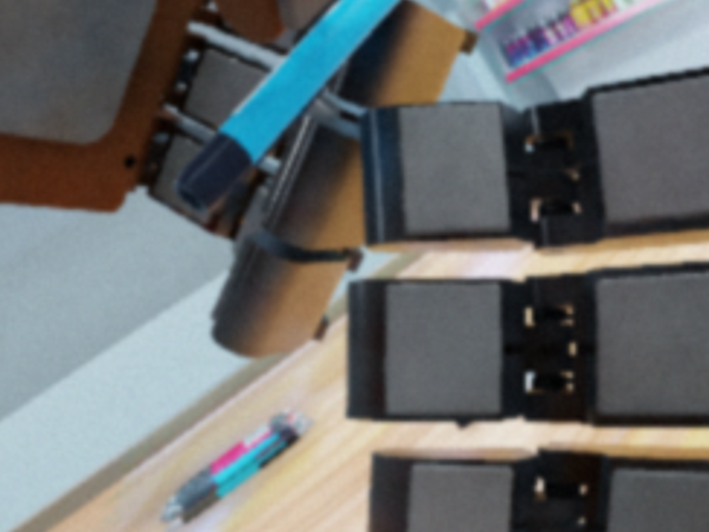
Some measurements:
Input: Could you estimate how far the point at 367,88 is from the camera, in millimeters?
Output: 162 mm.
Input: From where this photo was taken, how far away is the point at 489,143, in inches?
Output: 5.3 in.
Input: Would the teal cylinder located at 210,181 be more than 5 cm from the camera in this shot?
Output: Yep.
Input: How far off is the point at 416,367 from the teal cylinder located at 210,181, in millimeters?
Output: 53 mm.
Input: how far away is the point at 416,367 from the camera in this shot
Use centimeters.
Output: 13.5 cm.
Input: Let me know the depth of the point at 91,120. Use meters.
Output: 0.225 m.
